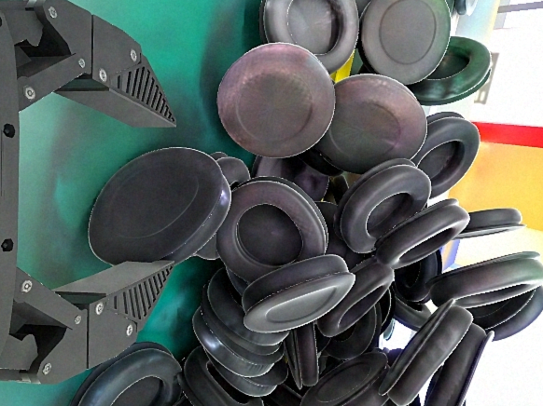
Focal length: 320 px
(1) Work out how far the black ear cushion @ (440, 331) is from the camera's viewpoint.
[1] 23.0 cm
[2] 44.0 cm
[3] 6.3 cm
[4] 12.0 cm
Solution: [1]
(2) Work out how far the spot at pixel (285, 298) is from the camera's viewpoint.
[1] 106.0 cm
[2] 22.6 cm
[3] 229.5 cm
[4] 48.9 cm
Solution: [2]
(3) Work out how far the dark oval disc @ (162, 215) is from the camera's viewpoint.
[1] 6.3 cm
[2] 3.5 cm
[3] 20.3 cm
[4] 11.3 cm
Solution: [3]
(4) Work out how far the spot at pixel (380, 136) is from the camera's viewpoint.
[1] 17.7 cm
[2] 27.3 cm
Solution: [2]
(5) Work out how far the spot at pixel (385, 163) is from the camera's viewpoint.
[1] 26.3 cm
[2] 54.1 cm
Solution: [1]
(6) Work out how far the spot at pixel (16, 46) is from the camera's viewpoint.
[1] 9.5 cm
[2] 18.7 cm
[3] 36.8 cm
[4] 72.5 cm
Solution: [1]
